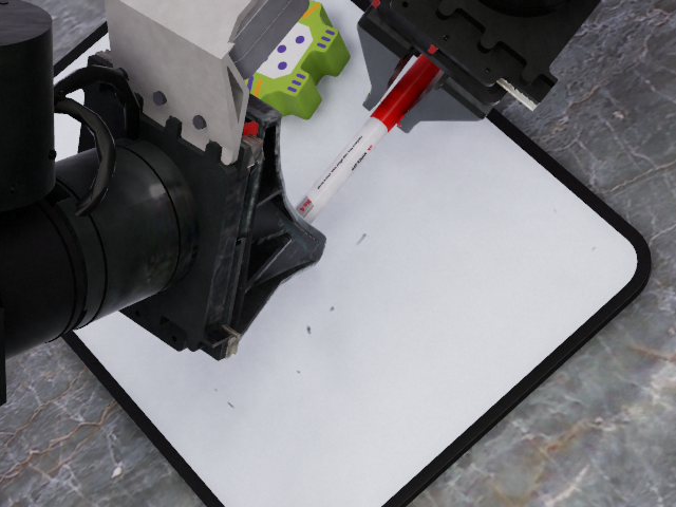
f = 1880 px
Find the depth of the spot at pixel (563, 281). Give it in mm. 798
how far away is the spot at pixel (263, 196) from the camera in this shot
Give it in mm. 700
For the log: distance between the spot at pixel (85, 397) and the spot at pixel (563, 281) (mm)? 220
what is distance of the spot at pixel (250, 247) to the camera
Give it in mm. 706
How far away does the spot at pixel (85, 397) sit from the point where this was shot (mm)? 841
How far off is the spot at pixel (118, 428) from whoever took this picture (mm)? 829
